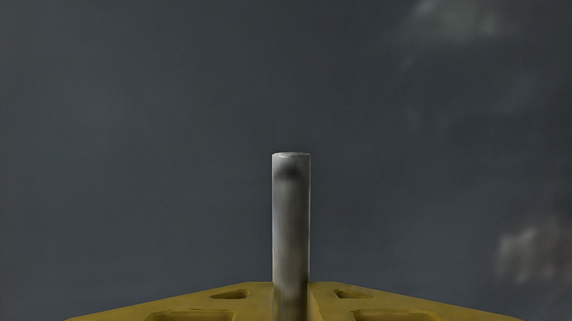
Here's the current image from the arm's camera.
Estimate depth: the grey metal rod @ [297, 252]. Roughly is fine.
Answer: about 3 inches
Range to the surface at [381, 91]? Roughly is fine.
Answer: about 6 inches
What's the depth of the surface at [132, 296] in this frame? Roughly is fine.
Answer: about 6 inches
the depth at the surface at [429, 224]? Roughly is fine.
Answer: about 6 inches
From this vantage point, how far off is the surface at [44, 183]? Roughly is fine.
Answer: about 5 inches
Determine whether the surface at [217, 7] is positioned at a distance of less than 10 inches from the camera. True or false?
Answer: true
Please compute the straight-line distance between the surface at [429, 224] and the grey metal rod @ [297, 252]. Roughly is fine.
Answer: about 3 inches
